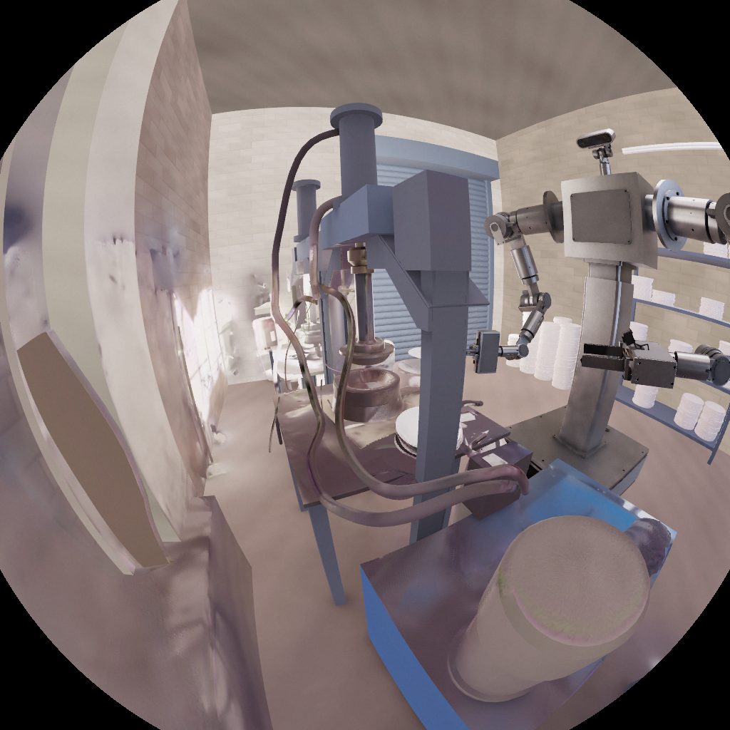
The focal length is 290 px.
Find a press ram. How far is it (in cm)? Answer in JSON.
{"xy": [363, 290], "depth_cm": 75.7}
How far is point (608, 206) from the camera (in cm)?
57.5
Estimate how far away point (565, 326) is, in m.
2.15
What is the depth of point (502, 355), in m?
1.04
